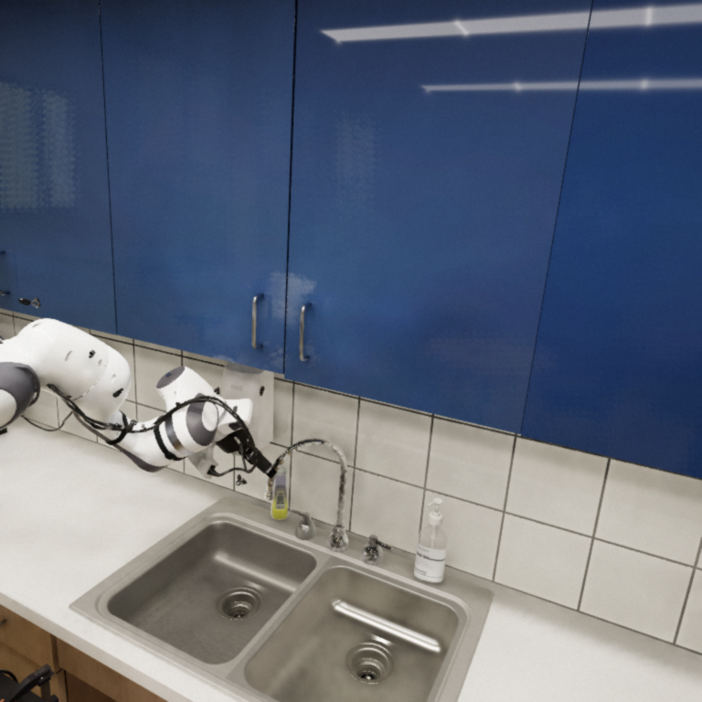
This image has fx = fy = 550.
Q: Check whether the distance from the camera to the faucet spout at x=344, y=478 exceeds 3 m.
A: No
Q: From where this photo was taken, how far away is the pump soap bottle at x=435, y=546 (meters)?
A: 1.35 m
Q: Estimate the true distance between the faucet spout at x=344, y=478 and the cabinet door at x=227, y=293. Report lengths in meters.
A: 0.60 m
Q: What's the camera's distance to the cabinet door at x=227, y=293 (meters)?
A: 1.11 m
